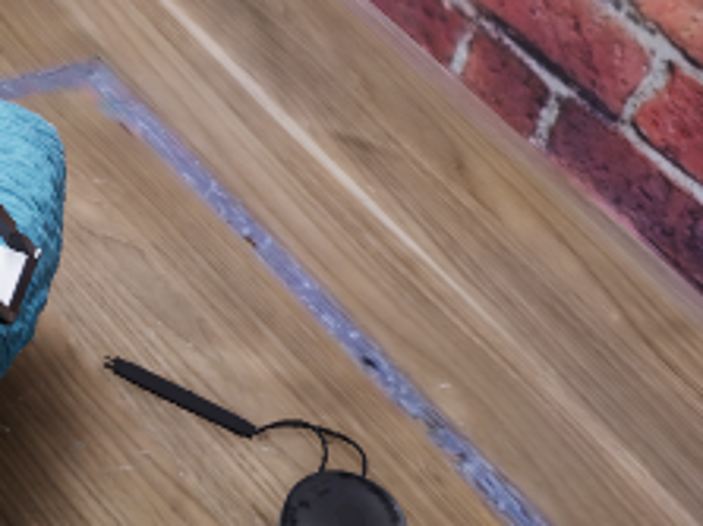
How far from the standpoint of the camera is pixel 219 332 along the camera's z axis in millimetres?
834

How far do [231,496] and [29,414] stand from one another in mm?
117

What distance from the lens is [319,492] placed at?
74.8 cm

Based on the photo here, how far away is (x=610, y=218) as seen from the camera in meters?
1.04

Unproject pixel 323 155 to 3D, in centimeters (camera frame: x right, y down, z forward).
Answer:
(-2.1, -7.4, 98.8)

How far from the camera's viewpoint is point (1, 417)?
29.04 inches

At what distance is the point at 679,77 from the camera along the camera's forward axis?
0.98m

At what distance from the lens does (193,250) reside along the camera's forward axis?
2.882ft

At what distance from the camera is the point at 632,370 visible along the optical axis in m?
0.93

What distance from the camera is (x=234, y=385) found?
0.81 metres

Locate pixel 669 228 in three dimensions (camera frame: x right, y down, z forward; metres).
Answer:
(0.221, -0.023, 1.020)

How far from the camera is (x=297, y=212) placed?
0.94 meters

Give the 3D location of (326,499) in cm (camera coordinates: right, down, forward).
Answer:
(-1.4, 12.6, 74.6)
